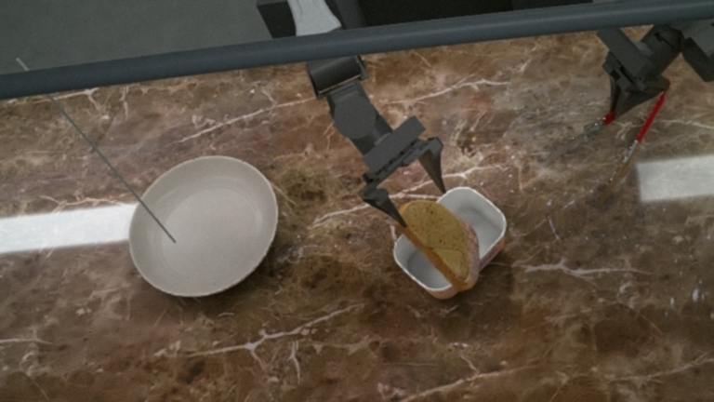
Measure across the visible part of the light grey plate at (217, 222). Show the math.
Actual size ≈ 25.0 cm
Edges: (148, 281), (258, 171)
Apparent size = √((258 − 148)² + (281 − 171)²) = 156 px
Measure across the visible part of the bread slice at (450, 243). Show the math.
Actual size ≈ 15.1 cm
Edges: (409, 202), (478, 272)
Apparent size = √((478 − 409)² + (272 − 202)²) = 98 px
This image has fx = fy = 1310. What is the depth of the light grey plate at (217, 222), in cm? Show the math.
Distance = focal length × actual size / apparent size = 1310 × 25.0 / 156 = 209.9 cm
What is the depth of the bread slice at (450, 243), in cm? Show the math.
Distance = focal length × actual size / apparent size = 1310 × 15.1 / 98 = 201.8 cm
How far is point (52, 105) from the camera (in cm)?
232.9
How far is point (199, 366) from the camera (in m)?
2.023
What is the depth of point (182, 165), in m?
2.160
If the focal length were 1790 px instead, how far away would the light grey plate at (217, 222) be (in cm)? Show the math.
Distance = focal length × actual size / apparent size = 1790 × 25.0 / 156 = 286.9 cm
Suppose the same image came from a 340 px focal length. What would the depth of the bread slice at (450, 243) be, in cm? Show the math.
Distance = focal length × actual size / apparent size = 340 × 15.1 / 98 = 52.4 cm
